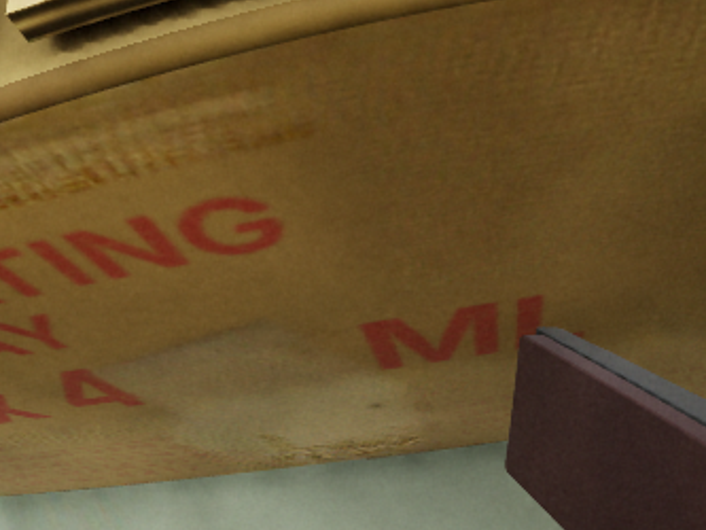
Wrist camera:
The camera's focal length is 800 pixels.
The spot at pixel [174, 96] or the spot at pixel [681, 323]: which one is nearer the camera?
spot at pixel [174, 96]
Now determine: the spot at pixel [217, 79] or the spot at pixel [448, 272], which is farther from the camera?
spot at pixel [448, 272]
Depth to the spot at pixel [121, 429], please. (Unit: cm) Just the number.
19.5
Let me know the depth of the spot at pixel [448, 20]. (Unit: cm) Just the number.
7.4
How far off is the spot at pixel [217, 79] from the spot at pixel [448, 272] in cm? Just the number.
6.0
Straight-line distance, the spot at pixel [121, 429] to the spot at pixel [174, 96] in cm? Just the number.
13.6
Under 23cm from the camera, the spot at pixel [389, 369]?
yes
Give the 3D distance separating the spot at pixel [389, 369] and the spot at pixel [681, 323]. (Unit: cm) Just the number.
6.5
